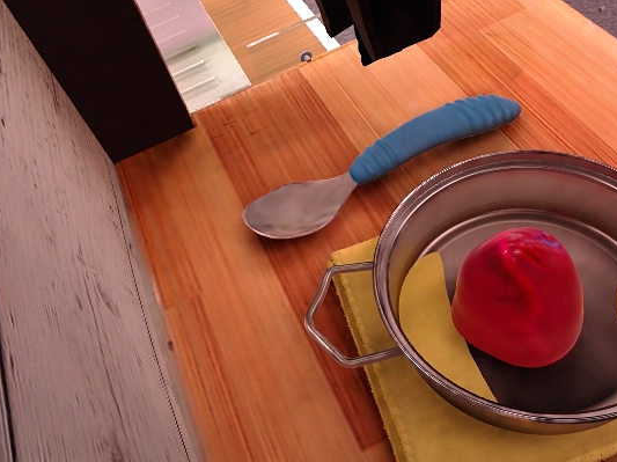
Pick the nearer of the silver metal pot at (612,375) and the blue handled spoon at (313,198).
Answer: the silver metal pot
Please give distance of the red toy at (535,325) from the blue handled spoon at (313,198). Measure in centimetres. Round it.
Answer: 12 cm
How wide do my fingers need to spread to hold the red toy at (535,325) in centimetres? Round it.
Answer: 4 cm
